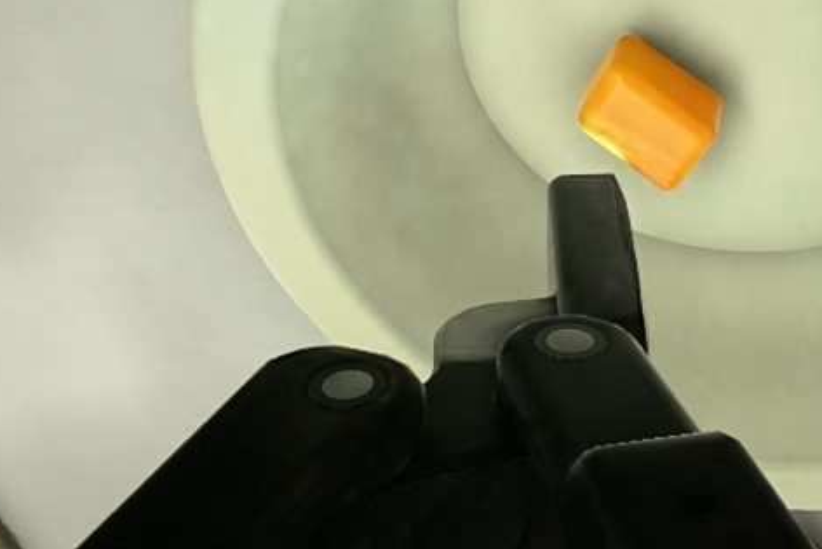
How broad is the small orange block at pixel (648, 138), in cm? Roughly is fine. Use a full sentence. A grasp on the small orange block at pixel (648, 138) requires a jaw opening of about 2 centimeters.
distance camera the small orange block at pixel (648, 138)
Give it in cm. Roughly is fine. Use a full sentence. The distance from the camera to the small orange block at pixel (648, 138) is 25 centimeters.
